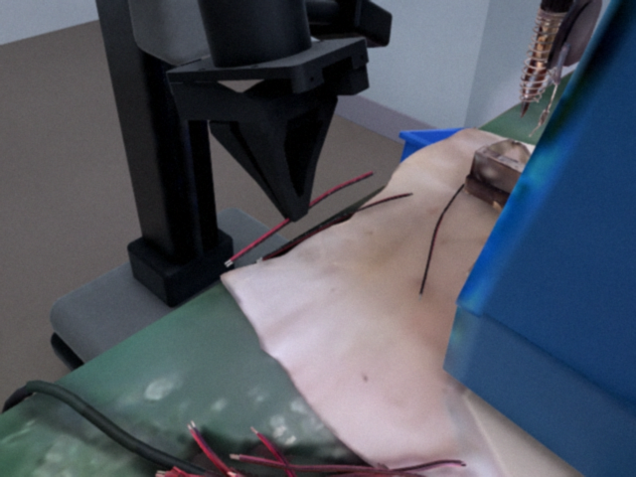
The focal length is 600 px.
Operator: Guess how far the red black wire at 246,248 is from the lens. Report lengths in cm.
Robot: approx. 34.6 cm
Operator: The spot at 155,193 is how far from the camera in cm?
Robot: approx. 98.6 cm
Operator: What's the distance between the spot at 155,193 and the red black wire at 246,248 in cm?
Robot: approx. 68.3 cm
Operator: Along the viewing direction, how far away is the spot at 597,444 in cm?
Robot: approx. 26.2 cm
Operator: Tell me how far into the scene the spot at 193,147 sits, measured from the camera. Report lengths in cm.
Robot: approx. 97.4 cm
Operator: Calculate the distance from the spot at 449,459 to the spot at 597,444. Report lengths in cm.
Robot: approx. 6.7 cm
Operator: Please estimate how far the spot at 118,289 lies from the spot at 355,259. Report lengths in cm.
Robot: approx. 84.1 cm
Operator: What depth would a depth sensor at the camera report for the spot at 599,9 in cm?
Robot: approx. 37.2 cm
